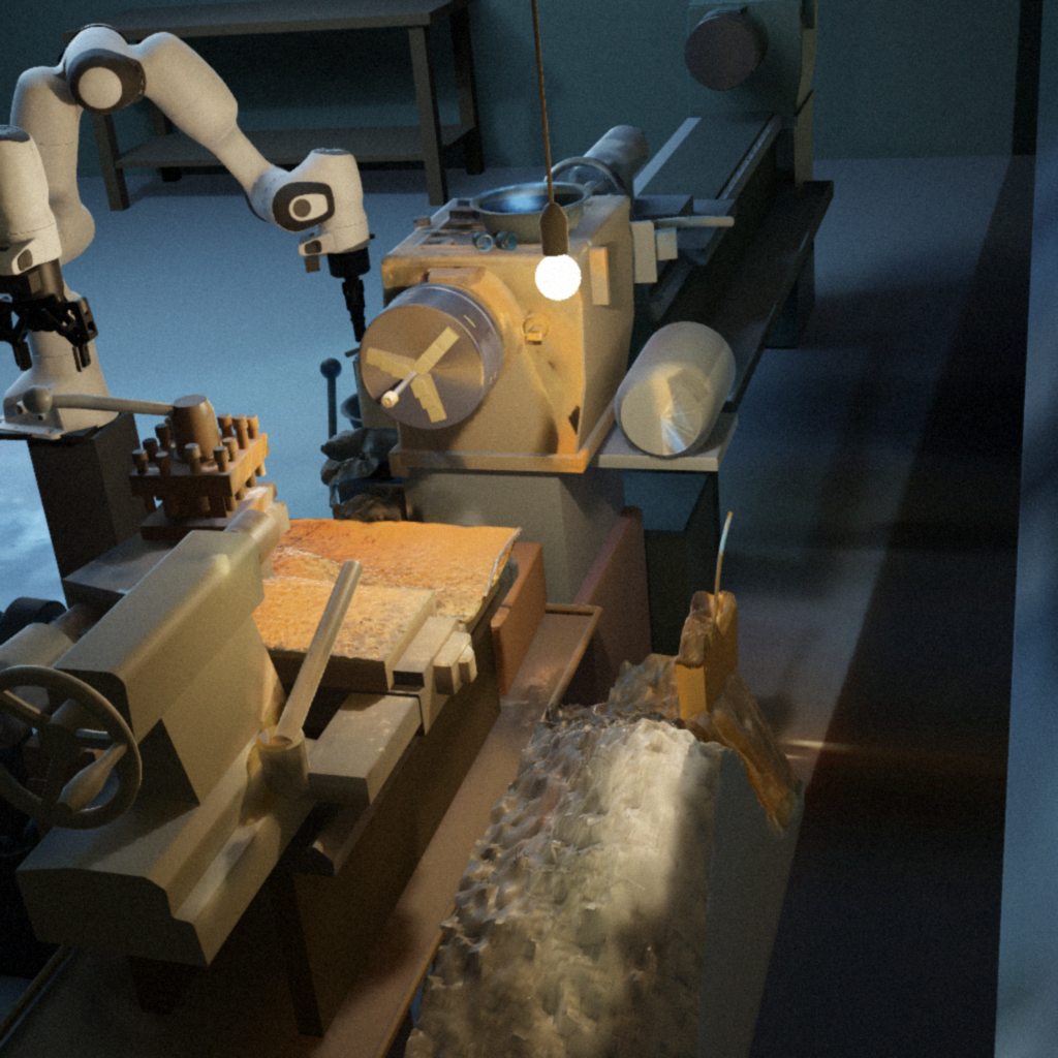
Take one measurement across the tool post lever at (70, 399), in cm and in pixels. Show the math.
Real span ≈ 16.1 cm
Edge pixels: (22, 399), (151, 401)
Span in pixels = sqrt((151 - 22)^2 + (401 - 399)^2) = 129 px
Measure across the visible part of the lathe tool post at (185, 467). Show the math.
Real span ≈ 19.0 cm
Edge pixels: (129, 480), (268, 449)
Span in pixels = sqrt((268 - 129)^2 + (480 - 449)^2) = 142 px
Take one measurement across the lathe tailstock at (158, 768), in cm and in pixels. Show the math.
Real span ≈ 40.2 cm
Edge pixels: (127, 593), (193, 964)
Span in pixels = sqrt((193 - 127)^2 + (964 - 593)^2) = 377 px
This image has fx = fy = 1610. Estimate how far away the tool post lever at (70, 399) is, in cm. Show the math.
Distance = focal length * real span / span in pixels = 1610 * 16.1 / 129 = 200.9 cm
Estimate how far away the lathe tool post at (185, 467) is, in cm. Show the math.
Distance = focal length * real span / span in pixels = 1610 * 19.0 / 142 = 215.4 cm
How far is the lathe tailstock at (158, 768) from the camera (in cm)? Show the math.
Distance = focal length * real span / span in pixels = 1610 * 40.2 / 377 = 171.7 cm
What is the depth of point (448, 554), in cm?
233.6
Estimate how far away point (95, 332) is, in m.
2.250
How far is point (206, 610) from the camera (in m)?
1.791
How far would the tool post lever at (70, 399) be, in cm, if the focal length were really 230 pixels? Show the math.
Distance = focal length * real span / span in pixels = 230 * 16.1 / 129 = 28.7 cm
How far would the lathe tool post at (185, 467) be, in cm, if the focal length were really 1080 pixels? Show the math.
Distance = focal length * real span / span in pixels = 1080 * 19.0 / 142 = 144.5 cm
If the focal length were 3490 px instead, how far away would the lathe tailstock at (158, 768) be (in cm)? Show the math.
Distance = focal length * real span / span in pixels = 3490 * 40.2 / 377 = 372.1 cm
